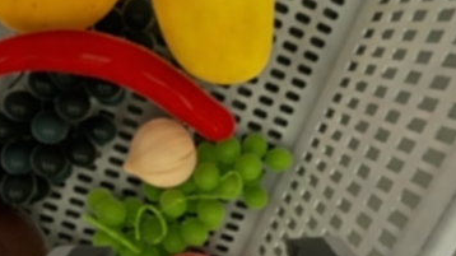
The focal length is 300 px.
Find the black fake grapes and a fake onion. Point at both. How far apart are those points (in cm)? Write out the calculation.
Black fake grapes: at (12, 181), depth: about 17.3 cm
Fake onion: at (171, 145), depth: about 16.8 cm
Offset across the image: about 9.4 cm
Depth offset = 17.3 - 16.8 = 0.5 cm
Distance = sqrt(offset across the image^2 + depth offset^2) = sqrt(9.4^2 + 0.5^2) = 9.4 cm
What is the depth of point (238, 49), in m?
0.149
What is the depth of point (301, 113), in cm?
20.9
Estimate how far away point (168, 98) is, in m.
0.167
